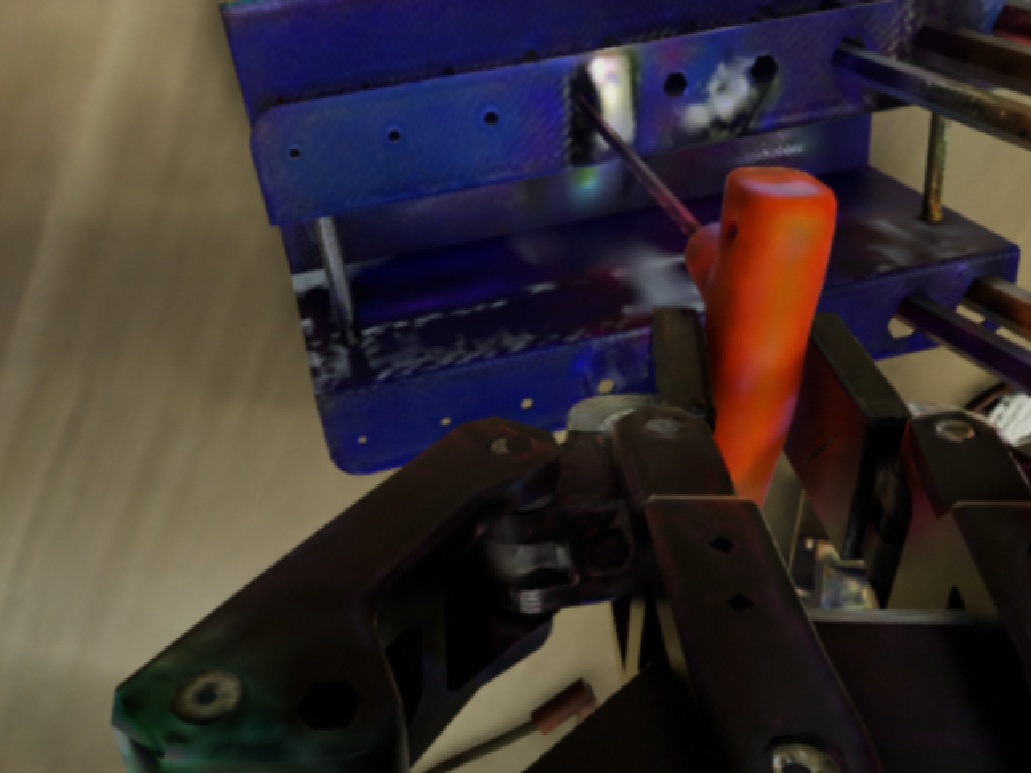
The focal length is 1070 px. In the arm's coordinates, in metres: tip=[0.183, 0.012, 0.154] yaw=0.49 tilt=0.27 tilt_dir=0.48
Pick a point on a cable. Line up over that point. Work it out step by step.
Cable: at (560, 708)
Going straight down, the gripper lands at: (500, 113)
Gap right in the image ≈ 0.022 m
Gap up in the image ≈ -0.236 m
Image right, in the arm's axes = (cos(yaw), sin(yaw)) = (cos(0.49), sin(0.49)) = (0.882, 0.471)
Image up, in the arm's axes = (-sin(yaw), cos(yaw)) = (-0.471, 0.882)
Move = gap right × image right + gap up × image up = 0.022 × (0.882, 0.471) + (-0.236) × (-0.471, 0.882) = (0.131, -0.198) m
New position = tip + move = (0.183, 0.012) + (0.131, -0.198) = (0.314, -0.186) m
Distance to move = √(0.131² + (-0.198)²) = 0.237 m
Lined up before the move (within 0.02 m)? 0.237 ≥ 0.02, so no
